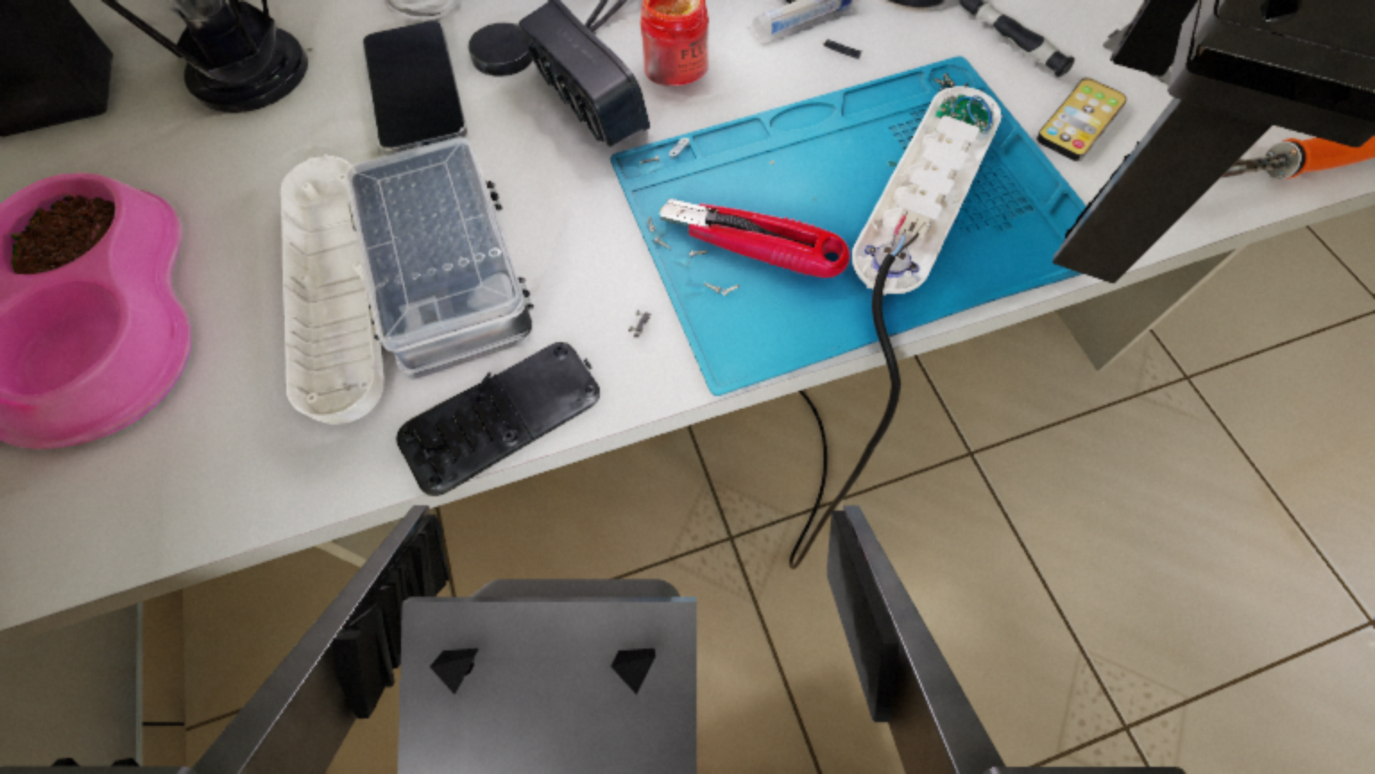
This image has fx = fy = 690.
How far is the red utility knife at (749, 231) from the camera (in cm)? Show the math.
Actual size ≈ 14.3 cm
Edges: (664, 204), (848, 262)
Size in the image = sqrt((848 - 664)^2 + (262 - 204)^2) = 193 px
Depth = focal length * actual size / size in the image = 690 * 14.3 / 193 = 51.1 cm
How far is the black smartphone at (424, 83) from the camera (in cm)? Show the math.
Actual size ≈ 7.1 cm
Edges: (370, 96), (454, 76)
Size in the image = sqrt((454 - 370)^2 + (96 - 76)^2) = 86 px
Depth = focal length * actual size / size in the image = 690 * 7.1 / 86 = 57.0 cm
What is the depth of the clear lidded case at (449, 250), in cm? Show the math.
Actual size ≈ 9.4 cm
Edges: (365, 277), (504, 233)
Size in the image = sqrt((504 - 365)^2 + (277 - 233)^2) = 146 px
Depth = focal length * actual size / size in the image = 690 * 9.4 / 146 = 44.4 cm
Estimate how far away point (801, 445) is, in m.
1.263
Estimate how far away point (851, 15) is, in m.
0.632
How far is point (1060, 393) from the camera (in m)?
1.303
